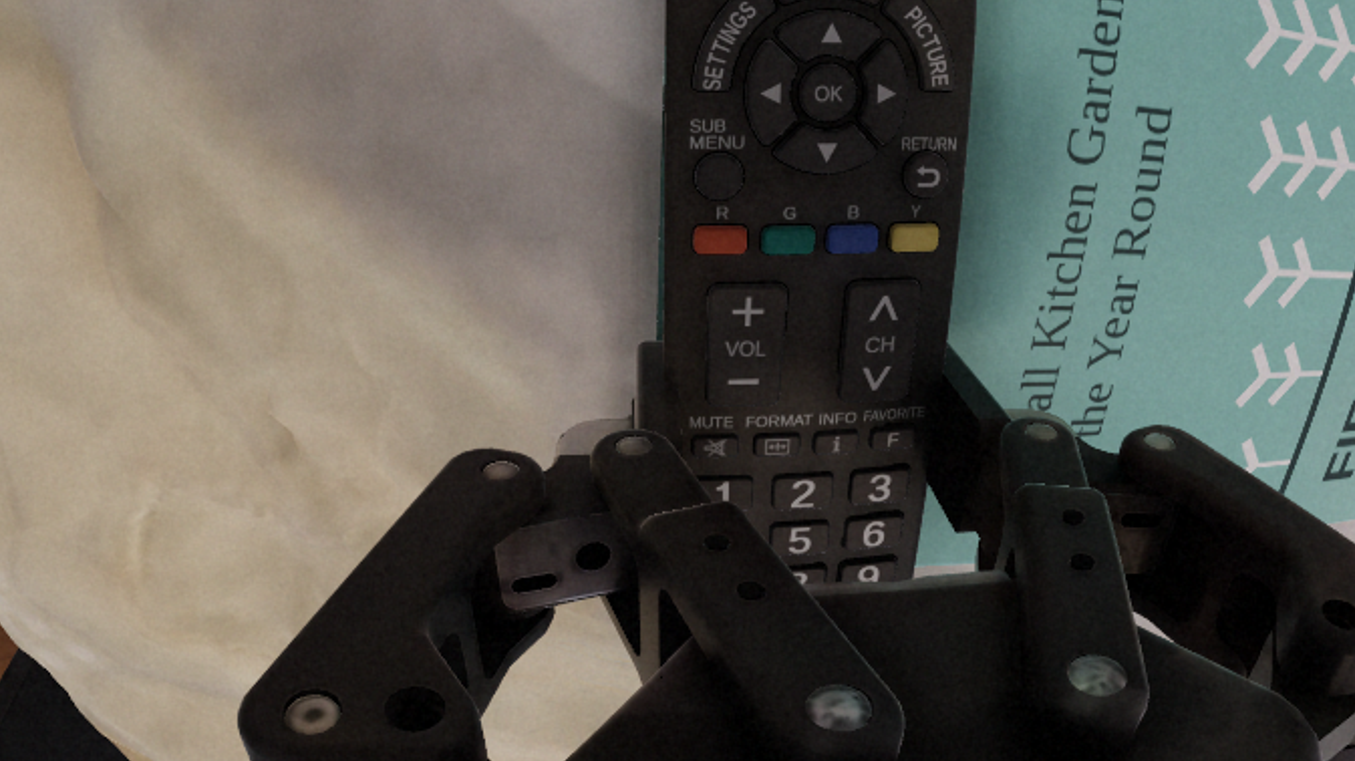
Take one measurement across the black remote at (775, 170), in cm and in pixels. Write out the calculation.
Real span ≈ 4.9 cm
Endpoints: (664, 170), (963, 171)
Span in the image = sqrt((963 - 664)^2 + (171 - 170)^2) = 299 px
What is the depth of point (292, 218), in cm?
17.7
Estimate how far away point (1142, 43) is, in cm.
15.3
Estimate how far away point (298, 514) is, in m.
0.206
